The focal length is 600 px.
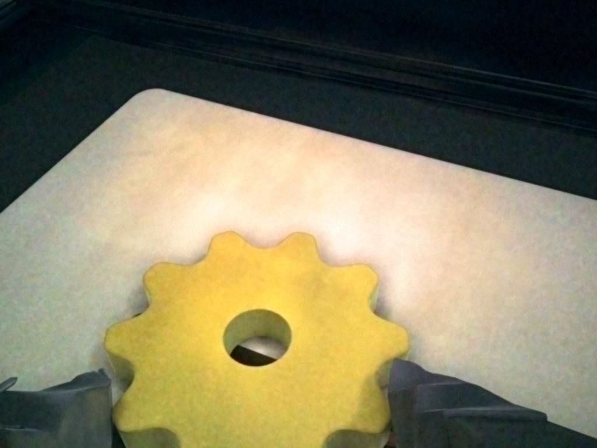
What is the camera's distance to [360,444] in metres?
0.097

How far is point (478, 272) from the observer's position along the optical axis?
0.128 metres

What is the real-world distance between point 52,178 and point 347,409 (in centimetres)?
9.7

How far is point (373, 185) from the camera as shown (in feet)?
0.483

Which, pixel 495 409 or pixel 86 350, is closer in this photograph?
pixel 495 409

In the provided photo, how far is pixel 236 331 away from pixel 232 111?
0.078 metres

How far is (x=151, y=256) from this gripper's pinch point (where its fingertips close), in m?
0.044

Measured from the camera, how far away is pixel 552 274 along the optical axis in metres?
0.127

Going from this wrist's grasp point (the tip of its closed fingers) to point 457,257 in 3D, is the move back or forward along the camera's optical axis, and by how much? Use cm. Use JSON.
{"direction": "forward", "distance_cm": 3.0}

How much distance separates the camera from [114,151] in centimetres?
15.7

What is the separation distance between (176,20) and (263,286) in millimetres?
344

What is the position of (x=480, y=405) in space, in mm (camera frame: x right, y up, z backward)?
(23, -23, -77)

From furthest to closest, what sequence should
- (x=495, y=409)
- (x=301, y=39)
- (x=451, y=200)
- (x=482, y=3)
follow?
1. (x=301, y=39)
2. (x=482, y=3)
3. (x=451, y=200)
4. (x=495, y=409)

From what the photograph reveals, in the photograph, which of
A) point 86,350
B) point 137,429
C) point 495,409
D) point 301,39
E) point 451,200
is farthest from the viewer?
point 301,39

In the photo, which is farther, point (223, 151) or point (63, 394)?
point (223, 151)

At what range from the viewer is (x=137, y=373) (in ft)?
0.331

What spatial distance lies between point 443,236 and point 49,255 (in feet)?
0.286

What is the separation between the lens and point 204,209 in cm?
14.2

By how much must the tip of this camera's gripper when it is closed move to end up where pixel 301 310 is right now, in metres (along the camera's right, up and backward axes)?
(0.009, 0.011, -0.010)

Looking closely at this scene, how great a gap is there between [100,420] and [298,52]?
321 mm

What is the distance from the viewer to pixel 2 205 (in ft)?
1.017

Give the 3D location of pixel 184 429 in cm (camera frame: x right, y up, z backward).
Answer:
(-1.8, -3.2, -9.4)

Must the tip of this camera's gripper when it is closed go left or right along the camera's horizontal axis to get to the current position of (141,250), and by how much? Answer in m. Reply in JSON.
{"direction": "left", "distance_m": 0.026}

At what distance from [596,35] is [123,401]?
0.332 m

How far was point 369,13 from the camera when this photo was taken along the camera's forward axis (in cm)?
37.2

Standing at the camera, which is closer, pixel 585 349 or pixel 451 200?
pixel 585 349

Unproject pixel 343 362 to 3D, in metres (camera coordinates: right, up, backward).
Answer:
(0.008, -0.023, -0.102)
